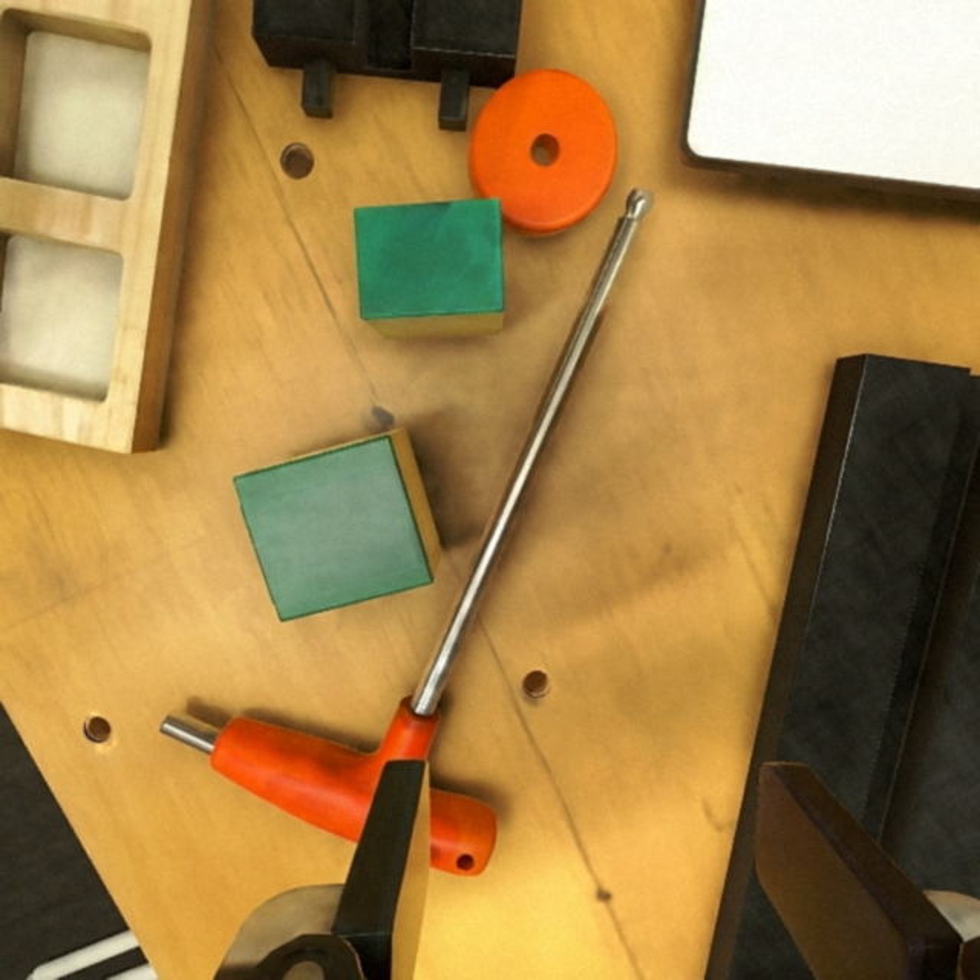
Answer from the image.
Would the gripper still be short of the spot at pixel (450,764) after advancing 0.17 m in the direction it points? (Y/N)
N
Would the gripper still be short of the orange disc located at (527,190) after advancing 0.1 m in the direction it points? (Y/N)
N
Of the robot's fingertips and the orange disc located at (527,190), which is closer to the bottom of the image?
the robot's fingertips
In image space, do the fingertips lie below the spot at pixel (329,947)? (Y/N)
N
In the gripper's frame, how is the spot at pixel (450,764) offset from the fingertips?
left by 0.029 m, down by 0.036 m, forward by 0.068 m
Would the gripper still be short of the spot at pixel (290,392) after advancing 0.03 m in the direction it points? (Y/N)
Y
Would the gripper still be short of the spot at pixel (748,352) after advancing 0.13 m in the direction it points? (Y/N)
N
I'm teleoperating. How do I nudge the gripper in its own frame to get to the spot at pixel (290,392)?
left by 0.073 m, up by 0.073 m, forward by 0.069 m
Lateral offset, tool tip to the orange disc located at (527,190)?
left by 0.008 m
